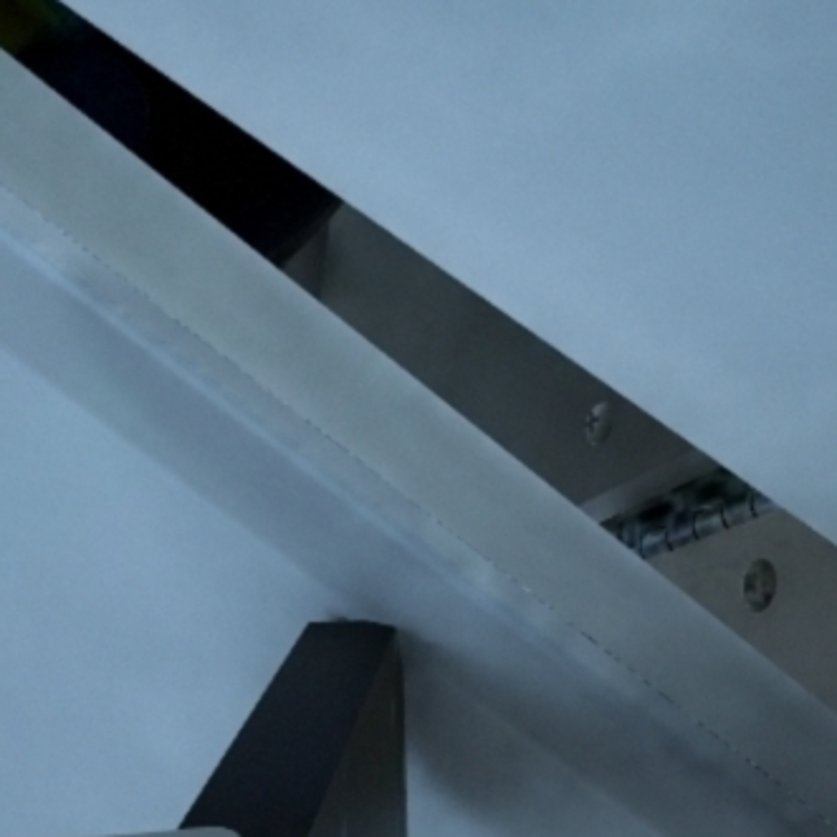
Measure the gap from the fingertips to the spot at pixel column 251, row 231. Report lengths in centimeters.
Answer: 27.7 cm.
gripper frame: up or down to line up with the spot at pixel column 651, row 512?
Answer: Down.
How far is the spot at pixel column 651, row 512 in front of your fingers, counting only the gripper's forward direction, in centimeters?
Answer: 18.7 cm.
